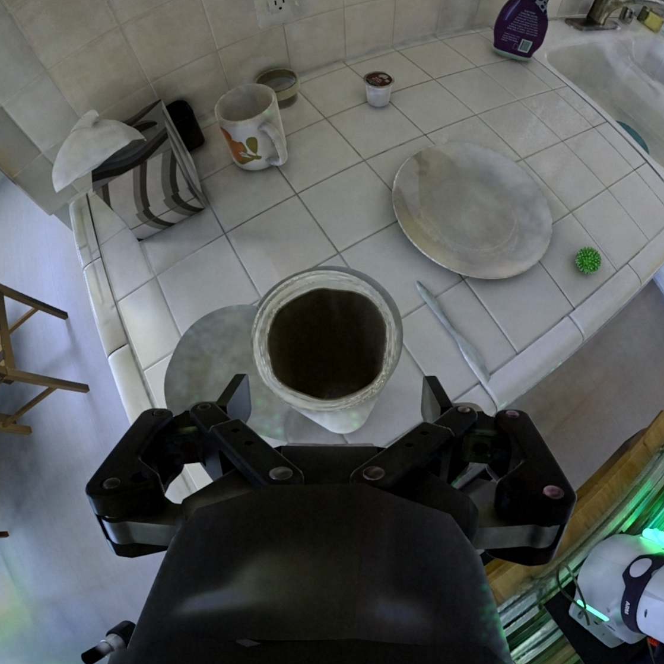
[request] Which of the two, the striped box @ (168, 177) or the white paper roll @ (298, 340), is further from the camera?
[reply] The striped box.
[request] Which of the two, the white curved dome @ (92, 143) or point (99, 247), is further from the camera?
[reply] Point (99, 247).
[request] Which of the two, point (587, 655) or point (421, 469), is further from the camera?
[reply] Point (587, 655).
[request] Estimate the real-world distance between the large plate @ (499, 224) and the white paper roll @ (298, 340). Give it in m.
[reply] About 0.383 metres.
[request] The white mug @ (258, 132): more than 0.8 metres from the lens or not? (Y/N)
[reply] N.
